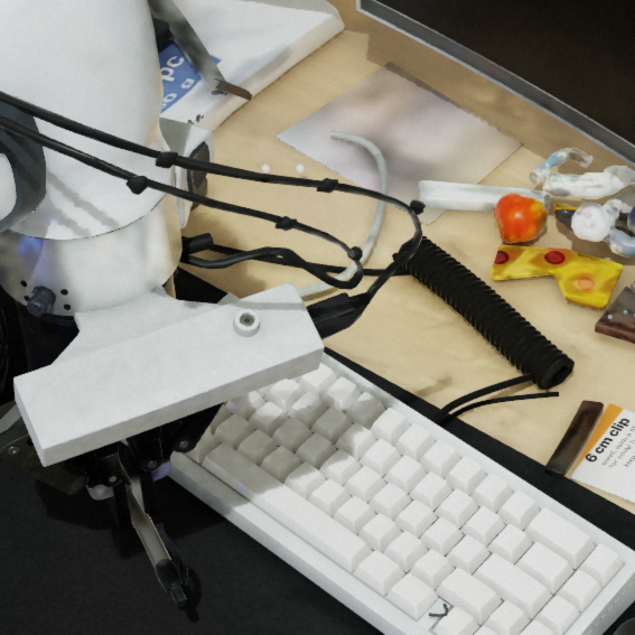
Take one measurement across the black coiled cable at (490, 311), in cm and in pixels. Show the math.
True size ≈ 2.6 cm
Endpoints: (476, 328), (502, 298)
Apparent size = sqrt((502 - 476)^2 + (328 - 298)^2) = 40 px
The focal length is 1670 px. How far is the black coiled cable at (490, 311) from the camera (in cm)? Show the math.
Distance = focal length * true size / apparent size = 1670 * 2.6 / 40 = 108.5 cm
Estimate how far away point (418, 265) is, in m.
1.103
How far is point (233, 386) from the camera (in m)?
0.738
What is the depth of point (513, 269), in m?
1.117
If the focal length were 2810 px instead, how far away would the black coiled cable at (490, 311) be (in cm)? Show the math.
Distance = focal length * true size / apparent size = 2810 * 2.6 / 40 = 182.7 cm
